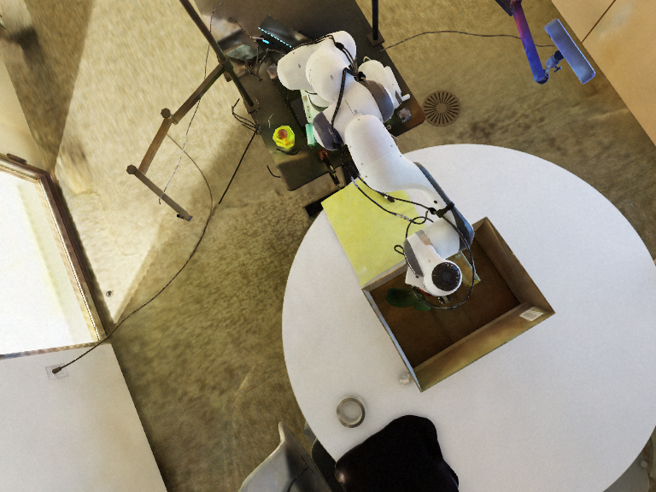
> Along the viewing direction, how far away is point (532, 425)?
roughly 138cm
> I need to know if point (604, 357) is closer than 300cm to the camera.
yes
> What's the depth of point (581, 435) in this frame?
roughly 136cm
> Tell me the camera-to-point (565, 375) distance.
roughly 139cm
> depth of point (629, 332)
roughly 138cm
